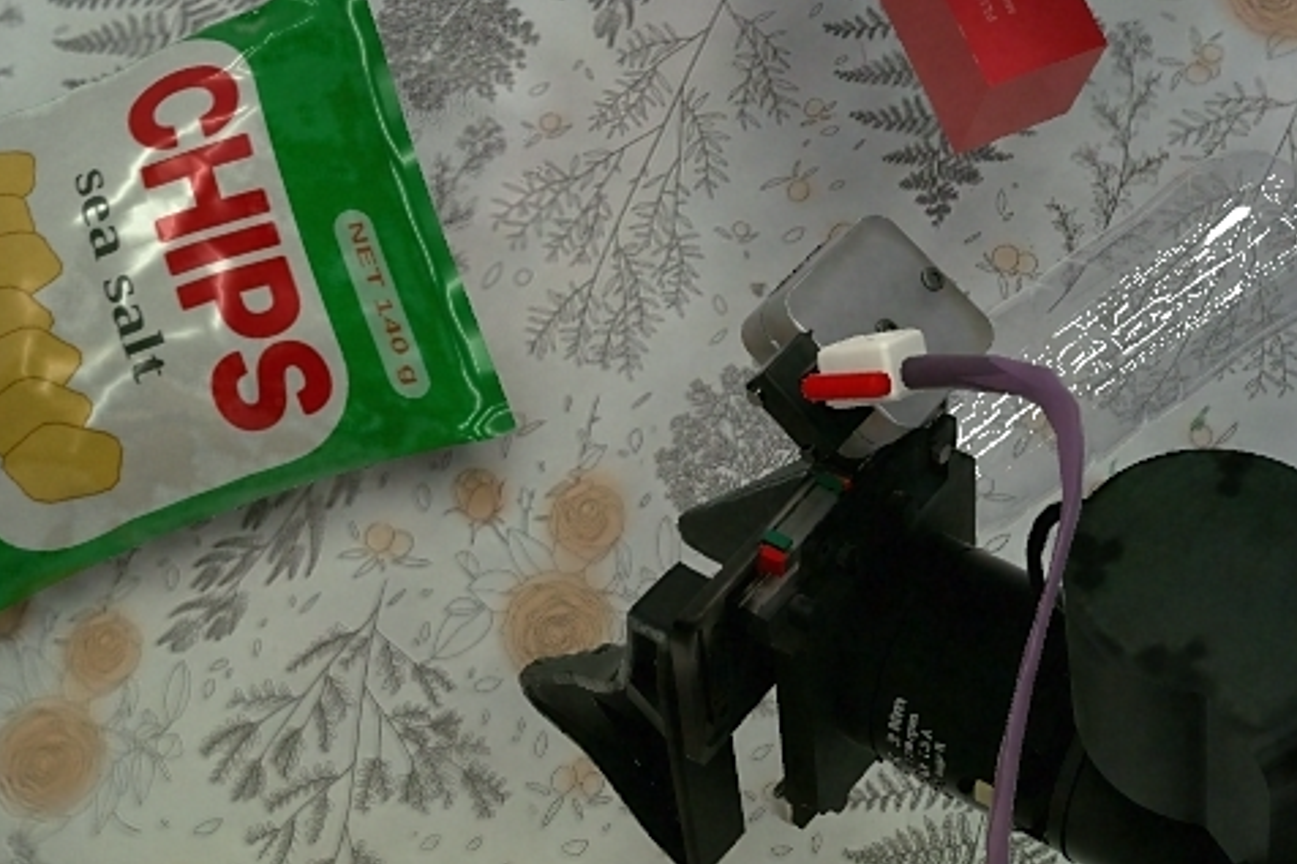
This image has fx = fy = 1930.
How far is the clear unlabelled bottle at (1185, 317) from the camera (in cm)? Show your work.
Physical span ~ 6.2 cm
Edge pixels: (1117, 223), (1224, 370)
Span in pixels = sqrt((1224 - 1117)**2 + (370 - 223)**2) = 182 px
Depth = focal length * physical span / span in pixels = 1930 * 6.2 / 182 = 65.7 cm
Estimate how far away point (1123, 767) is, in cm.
39.3
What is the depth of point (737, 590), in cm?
44.5
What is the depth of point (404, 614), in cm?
68.3
